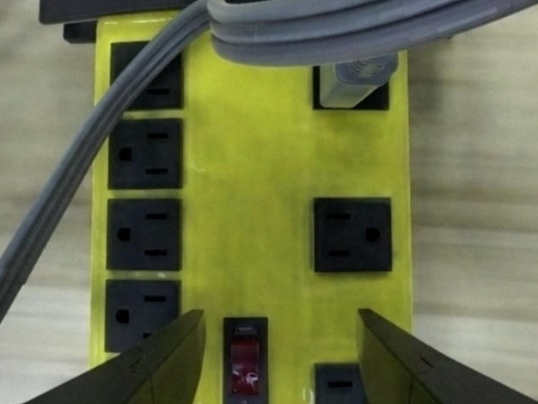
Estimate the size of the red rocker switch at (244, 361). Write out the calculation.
Physical span: about 1.8 cm
Opposite edges: (244, 342), (244, 394)
Span in the image = 394 - 342 = 52 px
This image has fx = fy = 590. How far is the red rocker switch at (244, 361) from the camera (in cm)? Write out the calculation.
Depth = focal length * physical span / span in the image = 590 * 1.8 / 52 = 20.4 cm
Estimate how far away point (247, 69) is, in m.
0.212
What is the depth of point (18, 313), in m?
0.251
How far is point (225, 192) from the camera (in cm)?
20.8
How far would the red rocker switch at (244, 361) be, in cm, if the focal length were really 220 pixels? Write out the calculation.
Depth = focal length * physical span / span in the image = 220 * 1.8 / 52 = 7.6 cm
